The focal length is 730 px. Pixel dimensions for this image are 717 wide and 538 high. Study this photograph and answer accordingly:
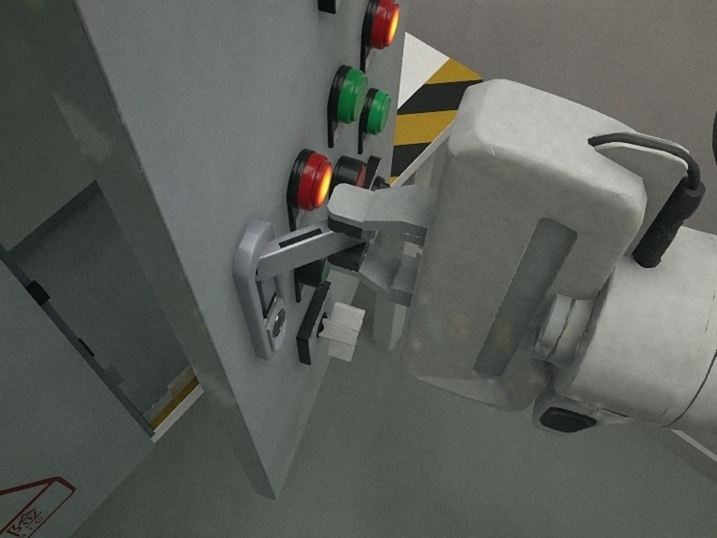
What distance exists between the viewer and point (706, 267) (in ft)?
0.957

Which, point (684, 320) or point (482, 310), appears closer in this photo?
point (684, 320)

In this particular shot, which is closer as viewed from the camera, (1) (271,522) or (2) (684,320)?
(2) (684,320)

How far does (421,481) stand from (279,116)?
3.970 feet

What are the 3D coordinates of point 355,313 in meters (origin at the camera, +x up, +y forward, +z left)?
(-0.032, 0.524, 0.002)

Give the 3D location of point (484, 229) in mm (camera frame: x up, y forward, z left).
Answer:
(15, 282, -49)

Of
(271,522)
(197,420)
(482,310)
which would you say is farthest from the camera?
(197,420)

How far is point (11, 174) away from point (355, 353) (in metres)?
0.980

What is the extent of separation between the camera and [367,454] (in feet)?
4.728

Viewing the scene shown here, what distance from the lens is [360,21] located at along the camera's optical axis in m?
0.414

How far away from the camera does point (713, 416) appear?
29.7 cm

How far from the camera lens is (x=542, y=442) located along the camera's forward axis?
1459 mm

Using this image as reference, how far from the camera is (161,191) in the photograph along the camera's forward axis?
0.734ft

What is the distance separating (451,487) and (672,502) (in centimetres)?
42.7

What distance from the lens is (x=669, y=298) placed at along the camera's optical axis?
286 mm

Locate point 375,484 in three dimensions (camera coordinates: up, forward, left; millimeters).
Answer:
(-417, 1414, -33)

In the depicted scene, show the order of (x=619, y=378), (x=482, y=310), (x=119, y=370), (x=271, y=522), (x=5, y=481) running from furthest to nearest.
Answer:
(x=271, y=522) → (x=119, y=370) → (x=5, y=481) → (x=482, y=310) → (x=619, y=378)

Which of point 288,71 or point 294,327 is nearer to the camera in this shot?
point 288,71

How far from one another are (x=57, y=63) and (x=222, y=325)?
0.168m

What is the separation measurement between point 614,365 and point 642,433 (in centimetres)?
130.1

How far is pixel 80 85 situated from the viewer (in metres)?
0.182

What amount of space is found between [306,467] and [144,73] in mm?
1311

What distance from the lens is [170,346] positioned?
708mm
